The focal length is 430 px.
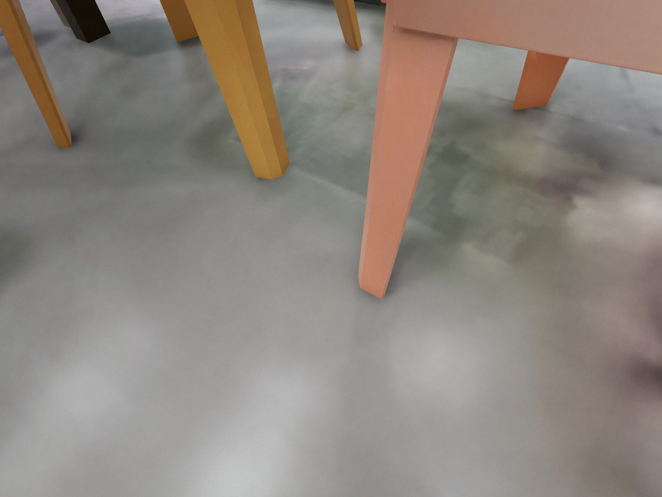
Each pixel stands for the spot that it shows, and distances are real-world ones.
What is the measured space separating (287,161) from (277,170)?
20 mm

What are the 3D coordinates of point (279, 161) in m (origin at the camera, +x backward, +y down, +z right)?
(-0.467, -0.098, -0.057)

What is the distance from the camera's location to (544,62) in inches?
17.78

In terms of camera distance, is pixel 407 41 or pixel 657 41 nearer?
pixel 657 41

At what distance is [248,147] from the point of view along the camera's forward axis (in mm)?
453

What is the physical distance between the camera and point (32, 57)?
47.2cm

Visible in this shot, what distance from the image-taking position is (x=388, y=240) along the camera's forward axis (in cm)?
30.4

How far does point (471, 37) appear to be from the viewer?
177mm

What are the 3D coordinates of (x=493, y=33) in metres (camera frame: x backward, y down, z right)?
(-0.171, -0.089, 0.066)

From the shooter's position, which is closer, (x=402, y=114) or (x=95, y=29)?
(x=402, y=114)

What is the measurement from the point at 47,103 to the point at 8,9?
10.8cm

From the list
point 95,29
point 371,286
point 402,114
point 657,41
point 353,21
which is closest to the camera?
point 657,41

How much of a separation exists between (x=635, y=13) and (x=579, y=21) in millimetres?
17

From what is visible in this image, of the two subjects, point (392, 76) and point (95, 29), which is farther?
point (95, 29)

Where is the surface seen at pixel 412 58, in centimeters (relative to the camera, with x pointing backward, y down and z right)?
(-20.6, -9.4, 4.0)

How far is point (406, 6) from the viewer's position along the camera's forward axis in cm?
18.4

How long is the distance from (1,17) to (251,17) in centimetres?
28.8

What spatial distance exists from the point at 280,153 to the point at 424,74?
11.00 inches

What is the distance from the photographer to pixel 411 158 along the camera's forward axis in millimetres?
245

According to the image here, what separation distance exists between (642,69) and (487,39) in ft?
0.187

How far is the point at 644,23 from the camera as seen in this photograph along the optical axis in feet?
0.459

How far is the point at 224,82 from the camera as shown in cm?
40.7

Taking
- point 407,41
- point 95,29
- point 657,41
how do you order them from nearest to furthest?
point 657,41 → point 407,41 → point 95,29
